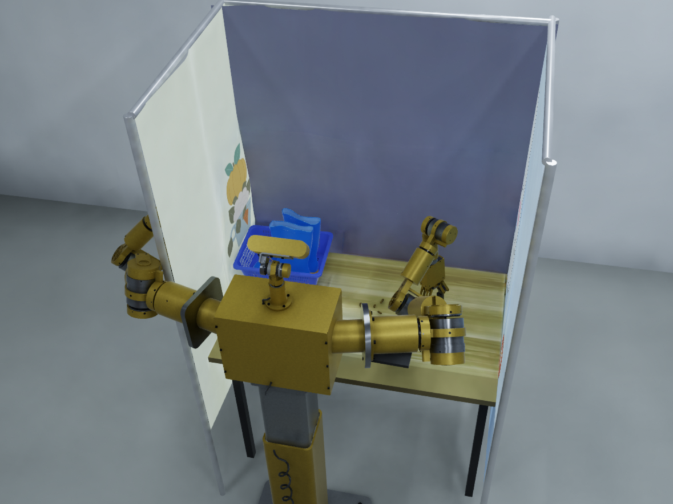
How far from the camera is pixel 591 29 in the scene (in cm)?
307.5

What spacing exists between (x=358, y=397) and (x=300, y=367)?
1389 mm

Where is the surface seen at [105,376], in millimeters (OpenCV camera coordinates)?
(-1102, 592, 3374)

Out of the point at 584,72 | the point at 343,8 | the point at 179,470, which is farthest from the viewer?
the point at 584,72

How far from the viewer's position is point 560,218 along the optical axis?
373.7cm

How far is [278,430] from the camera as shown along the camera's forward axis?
2145 mm

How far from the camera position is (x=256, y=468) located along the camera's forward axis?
2963 millimetres

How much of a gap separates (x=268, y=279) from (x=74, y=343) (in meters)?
1.982

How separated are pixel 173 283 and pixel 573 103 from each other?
7.150 ft

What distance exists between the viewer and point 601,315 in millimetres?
3575

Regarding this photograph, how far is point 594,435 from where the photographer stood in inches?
119.51

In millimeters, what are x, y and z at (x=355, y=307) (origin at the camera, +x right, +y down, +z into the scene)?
(70, 206, 2631)

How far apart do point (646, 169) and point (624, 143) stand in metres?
0.186

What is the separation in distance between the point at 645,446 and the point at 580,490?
0.383 m

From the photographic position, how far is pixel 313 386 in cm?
194.3

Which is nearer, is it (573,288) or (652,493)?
(652,493)

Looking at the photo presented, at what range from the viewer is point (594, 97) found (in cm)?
326.7

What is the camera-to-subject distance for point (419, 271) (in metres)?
2.222

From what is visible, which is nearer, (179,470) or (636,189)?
(179,470)

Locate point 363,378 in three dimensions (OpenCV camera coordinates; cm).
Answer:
(9.2, 42.5, 237.2)

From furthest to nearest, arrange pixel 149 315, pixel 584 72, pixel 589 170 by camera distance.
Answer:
pixel 589 170, pixel 584 72, pixel 149 315

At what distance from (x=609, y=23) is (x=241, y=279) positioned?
2.093 m
